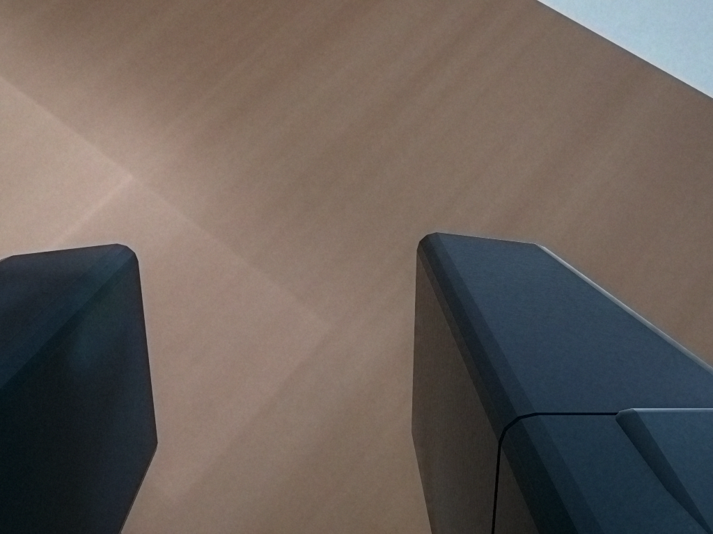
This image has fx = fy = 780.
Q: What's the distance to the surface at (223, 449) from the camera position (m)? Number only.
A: 0.155
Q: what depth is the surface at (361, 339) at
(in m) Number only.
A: 0.166
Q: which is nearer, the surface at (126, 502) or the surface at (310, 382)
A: surface at (126, 502)
